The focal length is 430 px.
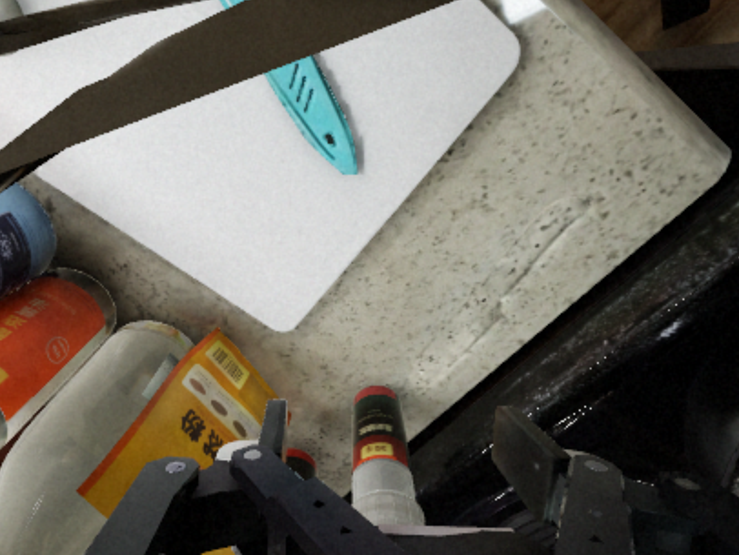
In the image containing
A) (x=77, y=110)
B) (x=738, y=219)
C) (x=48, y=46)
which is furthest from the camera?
(x=738, y=219)

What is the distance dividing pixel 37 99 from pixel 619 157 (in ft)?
1.235

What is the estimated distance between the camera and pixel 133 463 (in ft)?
0.724

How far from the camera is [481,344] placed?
358 millimetres

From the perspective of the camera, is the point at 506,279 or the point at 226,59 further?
the point at 506,279

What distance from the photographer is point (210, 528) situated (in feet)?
0.312

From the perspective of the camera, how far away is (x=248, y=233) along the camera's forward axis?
30.1 cm

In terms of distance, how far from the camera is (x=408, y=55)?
0.265 m

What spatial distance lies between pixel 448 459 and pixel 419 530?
279 mm

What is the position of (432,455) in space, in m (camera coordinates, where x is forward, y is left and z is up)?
(0.365, -0.049, -0.154)

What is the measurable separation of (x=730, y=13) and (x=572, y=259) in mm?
1077

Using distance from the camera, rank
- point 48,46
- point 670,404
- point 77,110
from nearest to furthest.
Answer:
1. point 77,110
2. point 48,46
3. point 670,404

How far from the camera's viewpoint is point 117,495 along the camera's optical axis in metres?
0.206

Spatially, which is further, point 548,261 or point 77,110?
point 548,261

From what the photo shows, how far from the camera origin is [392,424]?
324 mm

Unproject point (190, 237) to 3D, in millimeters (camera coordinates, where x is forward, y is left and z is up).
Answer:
(299, 134, 28)

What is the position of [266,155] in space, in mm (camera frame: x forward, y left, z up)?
(280, 71, 79)

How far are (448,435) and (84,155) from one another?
0.352 meters

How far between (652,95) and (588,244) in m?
0.094

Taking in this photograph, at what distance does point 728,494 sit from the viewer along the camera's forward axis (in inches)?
4.38

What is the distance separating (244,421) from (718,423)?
11.52 inches

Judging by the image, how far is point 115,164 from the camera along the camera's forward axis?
275mm
